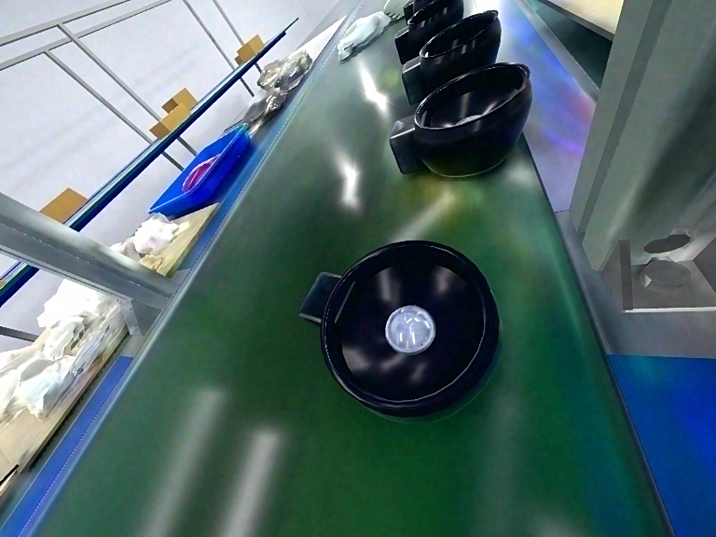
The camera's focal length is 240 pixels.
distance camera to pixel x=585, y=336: 4 inches
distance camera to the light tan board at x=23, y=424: 11 inches
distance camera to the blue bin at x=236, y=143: 22 inches
